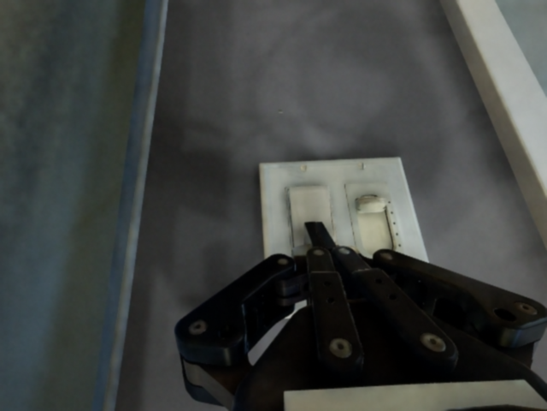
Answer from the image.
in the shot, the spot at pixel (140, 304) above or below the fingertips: below
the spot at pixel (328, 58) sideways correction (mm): 34 to the right
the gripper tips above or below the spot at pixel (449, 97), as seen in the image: below
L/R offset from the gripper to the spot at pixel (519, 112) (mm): 184 to the right
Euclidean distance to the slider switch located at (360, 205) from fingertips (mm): 44
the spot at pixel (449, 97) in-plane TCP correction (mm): 141 to the right and 91 up
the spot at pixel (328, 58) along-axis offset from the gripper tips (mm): 124
